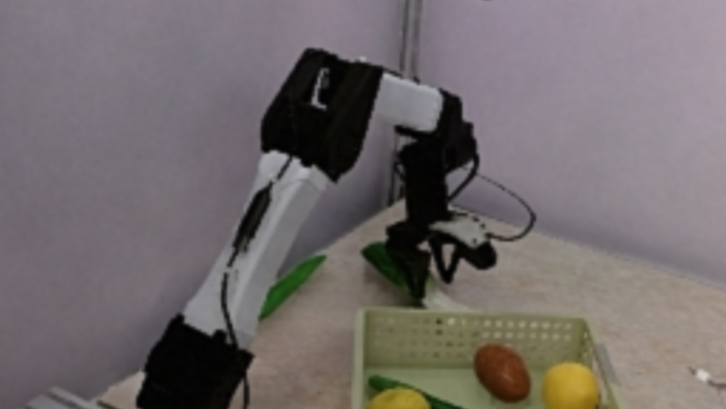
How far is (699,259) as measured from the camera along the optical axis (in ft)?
4.813

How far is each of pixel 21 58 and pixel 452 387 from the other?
603mm

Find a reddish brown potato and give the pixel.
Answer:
[492,370]

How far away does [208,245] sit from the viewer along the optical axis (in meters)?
1.330

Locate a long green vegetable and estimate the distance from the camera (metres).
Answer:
(293, 279), 1.348 metres

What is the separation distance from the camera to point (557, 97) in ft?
4.950

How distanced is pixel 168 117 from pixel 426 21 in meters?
0.574

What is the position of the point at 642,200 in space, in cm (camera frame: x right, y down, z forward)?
(45.4, -0.5, 148.6)

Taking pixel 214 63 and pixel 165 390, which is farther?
pixel 214 63

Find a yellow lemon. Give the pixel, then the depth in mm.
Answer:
[577, 396], 1054 mm

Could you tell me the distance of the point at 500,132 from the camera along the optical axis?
1589 mm

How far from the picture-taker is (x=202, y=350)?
0.943m

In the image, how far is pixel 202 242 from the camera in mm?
1317

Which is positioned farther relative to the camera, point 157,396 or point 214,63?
point 214,63

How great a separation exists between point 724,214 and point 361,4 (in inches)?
26.11

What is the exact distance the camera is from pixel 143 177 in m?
1.179

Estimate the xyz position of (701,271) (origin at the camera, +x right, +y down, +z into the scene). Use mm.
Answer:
(547, 110, 1471)

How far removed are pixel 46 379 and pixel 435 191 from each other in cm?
50.6

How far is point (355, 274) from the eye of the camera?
1412 mm
